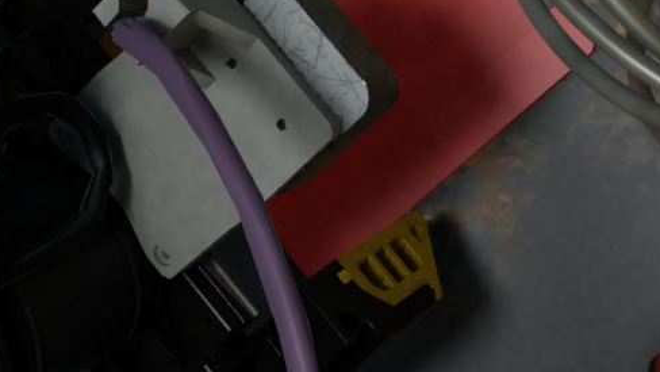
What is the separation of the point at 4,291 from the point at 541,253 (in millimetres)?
191

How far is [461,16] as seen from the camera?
774 millimetres

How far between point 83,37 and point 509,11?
0.145 m

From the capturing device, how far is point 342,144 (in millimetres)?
652

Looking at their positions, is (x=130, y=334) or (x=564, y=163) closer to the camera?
(x=130, y=334)

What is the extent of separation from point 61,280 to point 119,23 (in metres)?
0.078

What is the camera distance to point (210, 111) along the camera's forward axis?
0.572 m

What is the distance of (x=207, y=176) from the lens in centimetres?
64.8

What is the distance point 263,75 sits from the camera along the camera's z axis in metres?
0.638

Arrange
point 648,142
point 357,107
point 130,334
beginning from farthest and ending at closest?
point 648,142 → point 130,334 → point 357,107

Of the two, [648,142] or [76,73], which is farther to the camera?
[648,142]

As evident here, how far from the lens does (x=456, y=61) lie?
0.775 m

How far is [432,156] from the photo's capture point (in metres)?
0.776

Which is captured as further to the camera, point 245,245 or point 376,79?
point 245,245

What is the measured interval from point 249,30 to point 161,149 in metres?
0.040

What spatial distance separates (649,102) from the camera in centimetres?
61.5

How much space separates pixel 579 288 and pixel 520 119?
0.054 meters

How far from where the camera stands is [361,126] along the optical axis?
649 millimetres

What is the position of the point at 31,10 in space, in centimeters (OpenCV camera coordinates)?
(-8.0, -4.7, 69.9)

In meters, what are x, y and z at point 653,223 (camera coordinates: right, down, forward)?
(0.096, 0.011, 0.764)

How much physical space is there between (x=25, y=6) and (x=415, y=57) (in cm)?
13.4

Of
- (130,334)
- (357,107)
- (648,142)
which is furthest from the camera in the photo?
(648,142)

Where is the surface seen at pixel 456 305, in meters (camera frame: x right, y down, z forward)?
(0.038, 0.036, 0.780)
